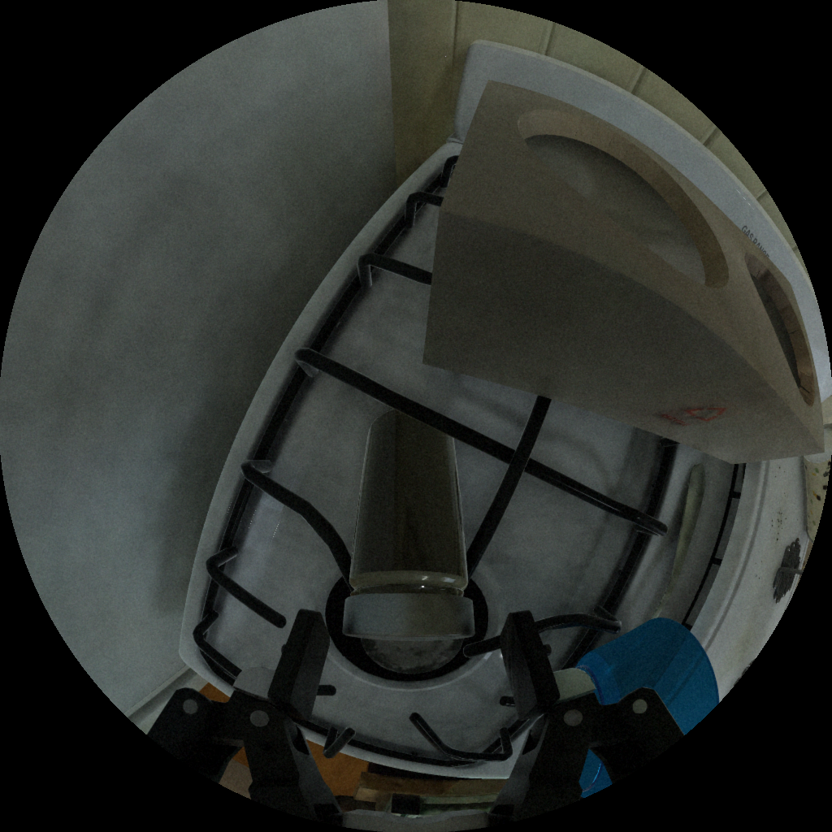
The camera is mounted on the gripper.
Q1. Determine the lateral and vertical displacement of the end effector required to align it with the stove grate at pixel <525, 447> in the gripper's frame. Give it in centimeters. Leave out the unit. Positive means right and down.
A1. [4.4, -5.2]

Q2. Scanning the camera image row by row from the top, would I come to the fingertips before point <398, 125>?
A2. no

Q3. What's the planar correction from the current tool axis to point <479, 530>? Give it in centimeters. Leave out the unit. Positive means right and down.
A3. [2.6, -2.1]

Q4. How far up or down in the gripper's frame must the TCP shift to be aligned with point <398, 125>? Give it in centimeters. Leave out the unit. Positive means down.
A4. -37.5

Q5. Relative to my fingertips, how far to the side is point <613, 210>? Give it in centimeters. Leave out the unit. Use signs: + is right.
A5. 10.6

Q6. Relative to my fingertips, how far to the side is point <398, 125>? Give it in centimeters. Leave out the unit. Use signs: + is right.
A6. -2.1

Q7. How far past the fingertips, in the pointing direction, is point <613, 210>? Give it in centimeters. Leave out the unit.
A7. 6.1

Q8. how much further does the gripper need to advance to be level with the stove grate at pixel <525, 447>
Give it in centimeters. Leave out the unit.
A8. 3.8

